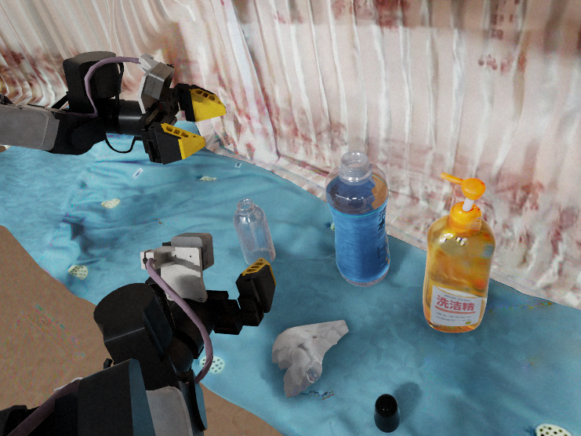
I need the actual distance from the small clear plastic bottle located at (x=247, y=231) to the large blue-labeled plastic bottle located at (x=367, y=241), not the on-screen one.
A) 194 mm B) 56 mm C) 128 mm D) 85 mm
A
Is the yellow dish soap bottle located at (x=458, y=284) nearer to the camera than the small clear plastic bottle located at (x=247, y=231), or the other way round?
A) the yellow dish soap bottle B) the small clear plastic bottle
A
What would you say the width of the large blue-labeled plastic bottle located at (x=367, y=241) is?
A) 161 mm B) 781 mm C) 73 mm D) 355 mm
C
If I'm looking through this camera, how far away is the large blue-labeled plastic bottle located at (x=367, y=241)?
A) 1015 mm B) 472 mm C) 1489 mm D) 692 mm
D
